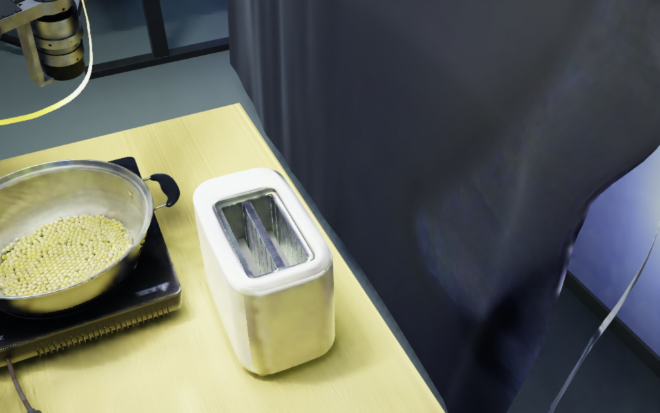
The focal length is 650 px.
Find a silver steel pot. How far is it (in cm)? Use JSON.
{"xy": [32, 201], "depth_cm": 98.7}
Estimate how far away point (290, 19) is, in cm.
179.2
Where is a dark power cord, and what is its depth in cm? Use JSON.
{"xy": [30, 411], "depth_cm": 77.1}
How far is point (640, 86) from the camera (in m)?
0.821
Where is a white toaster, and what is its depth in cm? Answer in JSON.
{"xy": [249, 251], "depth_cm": 89.3}
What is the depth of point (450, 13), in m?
1.189
